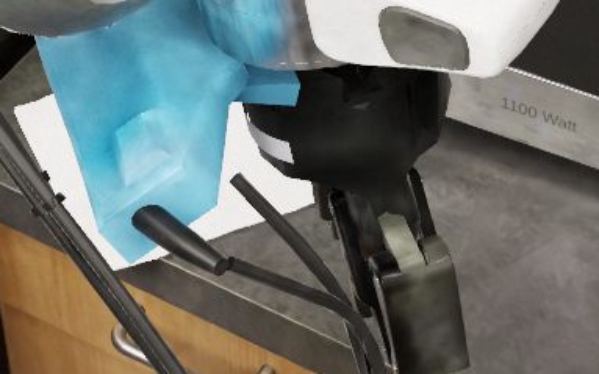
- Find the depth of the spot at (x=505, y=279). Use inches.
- 53.1 inches
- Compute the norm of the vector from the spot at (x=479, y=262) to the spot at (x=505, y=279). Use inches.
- 0.8 inches
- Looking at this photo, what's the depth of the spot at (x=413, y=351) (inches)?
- 33.3 inches
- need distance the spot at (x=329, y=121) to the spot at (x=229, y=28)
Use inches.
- 2.0 inches
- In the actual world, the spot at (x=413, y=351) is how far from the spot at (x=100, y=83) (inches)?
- 5.8 inches
